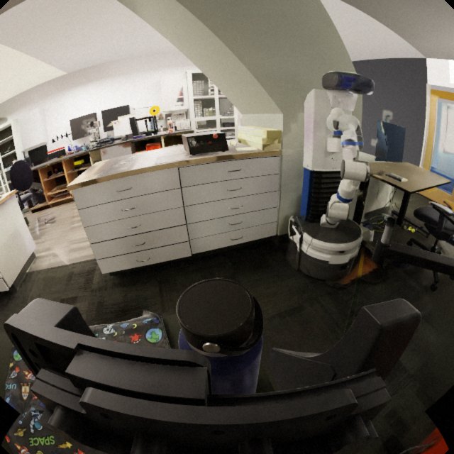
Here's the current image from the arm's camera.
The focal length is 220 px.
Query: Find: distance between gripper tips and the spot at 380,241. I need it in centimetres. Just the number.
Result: 28.4
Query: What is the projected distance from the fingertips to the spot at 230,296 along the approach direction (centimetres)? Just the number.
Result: 5.4
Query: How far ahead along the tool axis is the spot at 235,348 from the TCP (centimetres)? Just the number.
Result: 1.3
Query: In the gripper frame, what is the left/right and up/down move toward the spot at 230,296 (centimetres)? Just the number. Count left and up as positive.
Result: (-0.9, 1.7)
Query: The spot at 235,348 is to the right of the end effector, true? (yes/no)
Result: Yes
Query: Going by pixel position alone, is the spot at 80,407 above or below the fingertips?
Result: Below
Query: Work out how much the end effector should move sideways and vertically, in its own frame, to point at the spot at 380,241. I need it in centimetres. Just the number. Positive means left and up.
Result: (-24.4, 3.3)
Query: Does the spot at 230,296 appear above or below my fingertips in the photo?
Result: Above
